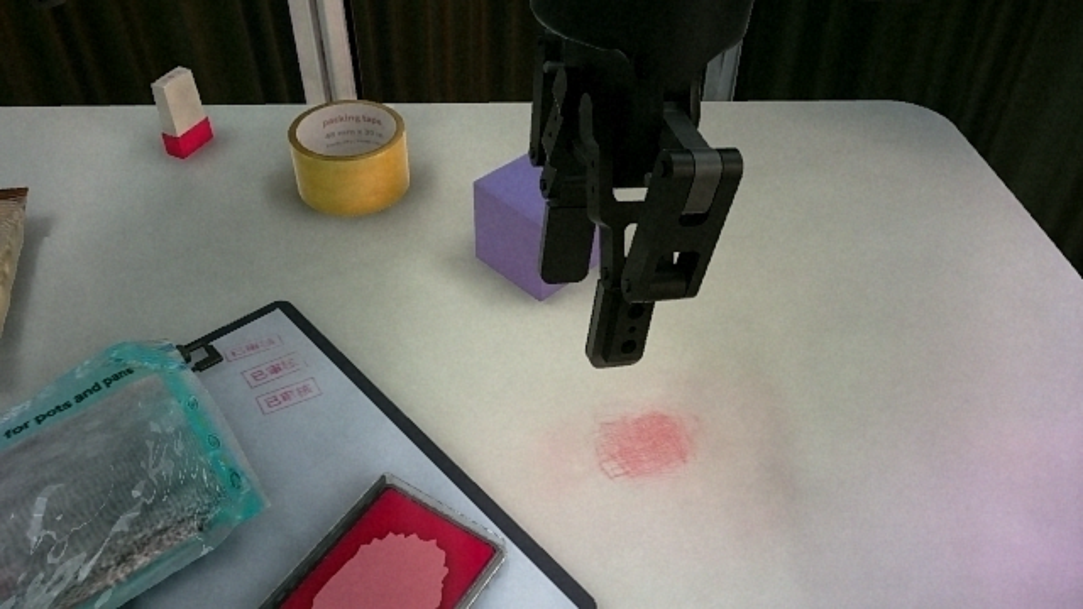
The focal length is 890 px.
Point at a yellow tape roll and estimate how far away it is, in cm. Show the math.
Position in the image: (339, 173)
Opposite edges: (294, 165), (406, 149)
Apparent span = √((406 - 294)² + (165 - 149)²) = 113 px
Real span ≈ 8.3 cm
Depth = focal length × real span / apparent span = 890 × 8.3 / 113 = 65.4 cm
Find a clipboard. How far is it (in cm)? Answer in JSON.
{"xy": [533, 548], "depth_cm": 46.5}
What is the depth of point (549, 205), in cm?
37.7
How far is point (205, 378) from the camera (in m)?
0.55
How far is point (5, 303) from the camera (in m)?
0.58
